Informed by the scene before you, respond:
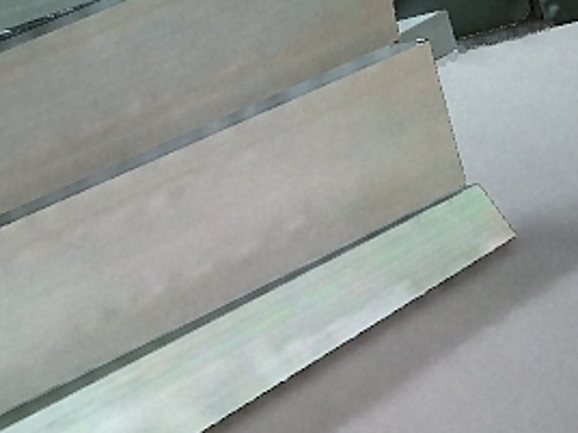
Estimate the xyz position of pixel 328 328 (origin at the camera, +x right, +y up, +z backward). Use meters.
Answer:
(0.005, -0.013, -0.489)

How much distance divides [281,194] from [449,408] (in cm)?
6.6

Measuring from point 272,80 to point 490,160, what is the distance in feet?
0.421

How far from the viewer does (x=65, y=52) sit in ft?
1.511

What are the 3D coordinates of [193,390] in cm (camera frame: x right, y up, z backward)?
(-1.0, -1.9, -46.0)

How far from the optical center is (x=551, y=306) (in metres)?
0.477

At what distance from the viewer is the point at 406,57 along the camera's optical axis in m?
0.522

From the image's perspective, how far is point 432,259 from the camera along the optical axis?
1.691 feet

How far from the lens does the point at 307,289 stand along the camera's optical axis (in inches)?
19.25

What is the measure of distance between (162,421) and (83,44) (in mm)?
43

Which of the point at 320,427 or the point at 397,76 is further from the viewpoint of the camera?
the point at 397,76

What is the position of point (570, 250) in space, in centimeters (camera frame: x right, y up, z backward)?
(3.4, -0.4, -51.5)

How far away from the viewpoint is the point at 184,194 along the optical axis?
0.473 m

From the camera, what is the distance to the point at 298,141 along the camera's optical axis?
19.55 inches

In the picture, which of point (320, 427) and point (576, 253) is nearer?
point (320, 427)

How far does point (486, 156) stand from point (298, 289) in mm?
147

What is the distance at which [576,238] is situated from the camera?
52.3 cm

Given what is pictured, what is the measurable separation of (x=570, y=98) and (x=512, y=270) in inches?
6.47

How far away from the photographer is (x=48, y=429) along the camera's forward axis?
0.435 meters

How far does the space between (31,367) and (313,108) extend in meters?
0.070
